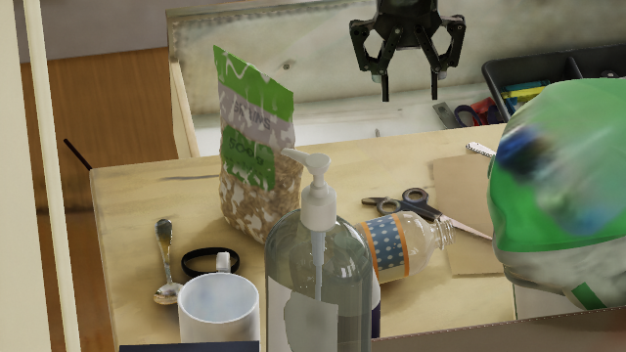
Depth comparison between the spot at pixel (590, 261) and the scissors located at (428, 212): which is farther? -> The scissors located at (428, 212).
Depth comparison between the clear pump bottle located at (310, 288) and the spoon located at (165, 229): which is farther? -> The spoon.
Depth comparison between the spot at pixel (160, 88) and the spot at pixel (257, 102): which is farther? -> The spot at pixel (160, 88).
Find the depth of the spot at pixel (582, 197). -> 2.38 meters.
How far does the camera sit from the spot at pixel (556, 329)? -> 2.34 meters.
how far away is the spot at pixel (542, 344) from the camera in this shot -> 2.32 meters.
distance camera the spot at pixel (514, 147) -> 2.46 meters.
